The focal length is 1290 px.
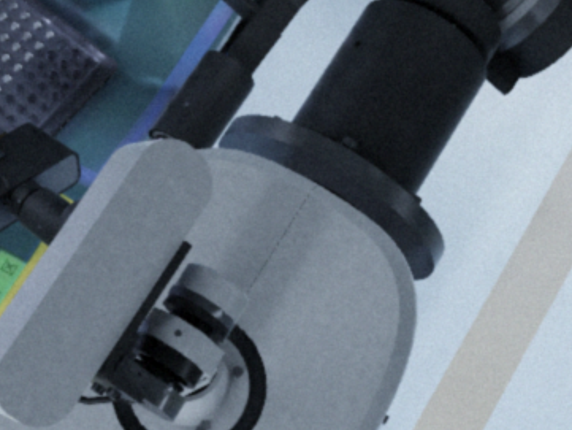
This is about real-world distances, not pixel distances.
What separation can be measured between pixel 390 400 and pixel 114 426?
165 millimetres

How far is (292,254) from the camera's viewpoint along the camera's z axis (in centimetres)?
78.4

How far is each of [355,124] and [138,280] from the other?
0.958 ft

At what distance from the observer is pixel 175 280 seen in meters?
0.778

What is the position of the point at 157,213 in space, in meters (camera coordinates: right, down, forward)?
(-0.062, -0.001, 0.625)

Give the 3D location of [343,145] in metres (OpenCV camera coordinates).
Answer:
(0.037, -0.046, 0.846)

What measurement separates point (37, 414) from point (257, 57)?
0.745 meters

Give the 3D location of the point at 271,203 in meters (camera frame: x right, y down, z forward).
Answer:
(-0.009, -0.007, 0.794)

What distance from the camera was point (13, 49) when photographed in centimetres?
151.4

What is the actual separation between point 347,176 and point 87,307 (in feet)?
0.868

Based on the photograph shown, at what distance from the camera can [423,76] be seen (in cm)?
88.6

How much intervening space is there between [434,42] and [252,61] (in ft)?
1.381

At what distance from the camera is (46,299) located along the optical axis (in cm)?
59.7

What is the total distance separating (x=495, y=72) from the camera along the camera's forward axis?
3.169ft

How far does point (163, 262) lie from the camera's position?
0.626 meters

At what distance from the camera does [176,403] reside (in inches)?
24.97

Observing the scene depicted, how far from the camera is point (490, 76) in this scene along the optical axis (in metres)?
0.967
